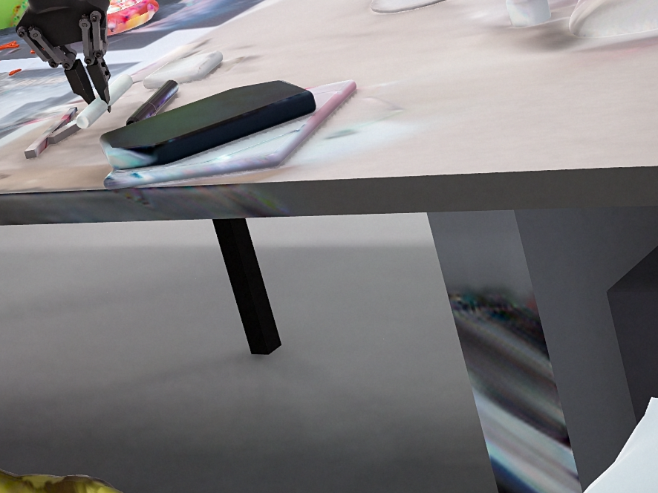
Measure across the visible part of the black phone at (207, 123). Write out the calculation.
Actual size: about 19.0 cm
Opposite edges: (107, 158), (305, 89)
Size in the image = sqrt((305 - 107)^2 + (158 - 89)^2) = 210 px
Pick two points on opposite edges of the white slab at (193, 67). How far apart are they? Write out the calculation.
Actual size: about 8.4 cm
Opposite edges: (144, 78), (221, 61)
Size in the image = sqrt((221 - 144)^2 + (78 - 61)^2) = 79 px
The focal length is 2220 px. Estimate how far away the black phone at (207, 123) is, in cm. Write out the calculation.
Distance from the camera = focal length * actual size / size in the image = 2220 * 19.0 / 210 = 200.9 cm
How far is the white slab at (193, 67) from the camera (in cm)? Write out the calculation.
Distance from the camera = focal length * actual size / size in the image = 2220 * 8.4 / 79 = 236.1 cm
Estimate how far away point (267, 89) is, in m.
2.05
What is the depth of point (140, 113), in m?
2.16
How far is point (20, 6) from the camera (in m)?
2.75
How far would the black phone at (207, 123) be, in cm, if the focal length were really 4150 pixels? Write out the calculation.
Distance from the camera = focal length * actual size / size in the image = 4150 * 19.0 / 210 = 375.5 cm
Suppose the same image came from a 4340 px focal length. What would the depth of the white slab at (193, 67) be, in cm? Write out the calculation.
Distance from the camera = focal length * actual size / size in the image = 4340 * 8.4 / 79 = 461.5 cm
